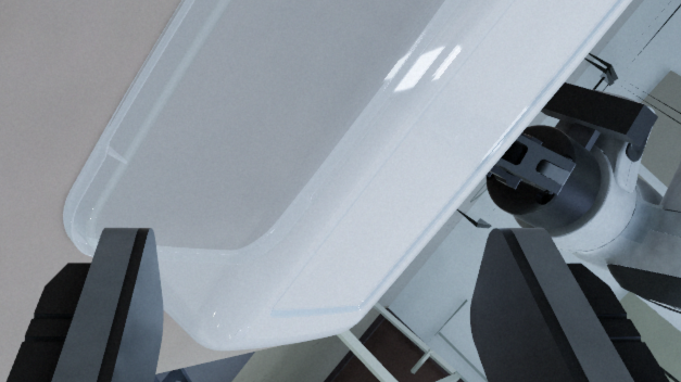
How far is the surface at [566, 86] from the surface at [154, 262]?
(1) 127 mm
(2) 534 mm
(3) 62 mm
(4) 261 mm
(2) 534 mm
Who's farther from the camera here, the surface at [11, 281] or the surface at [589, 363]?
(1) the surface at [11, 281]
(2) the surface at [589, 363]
(1) the surface at [11, 281]
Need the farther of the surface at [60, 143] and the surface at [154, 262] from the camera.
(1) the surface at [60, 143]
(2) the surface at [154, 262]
(1) the surface at [60, 143]
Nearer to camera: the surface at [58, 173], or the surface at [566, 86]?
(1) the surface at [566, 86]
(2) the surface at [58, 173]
(2) the surface at [58, 173]
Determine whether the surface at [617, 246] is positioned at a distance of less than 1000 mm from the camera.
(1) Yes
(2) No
(1) Yes
